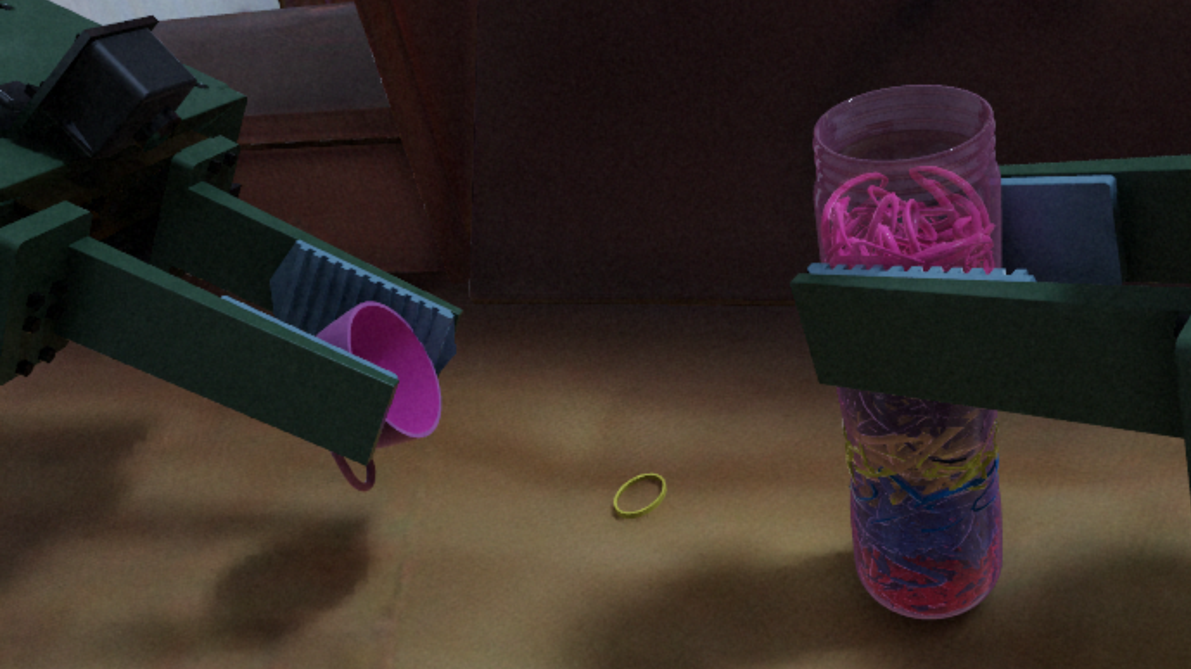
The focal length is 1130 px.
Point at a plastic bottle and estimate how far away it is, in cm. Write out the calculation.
Location: (880, 196)
Opposite edges: (816, 179), (1000, 179)
Span in the image = 1000 - 816 = 184 px
Physical span ≈ 3.4 cm
Depth = focal length · physical span / span in the image = 1130 · 3.4 / 184 = 20.9 cm
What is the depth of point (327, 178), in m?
0.44
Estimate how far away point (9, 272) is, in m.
0.24
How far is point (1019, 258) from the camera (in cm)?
23.4
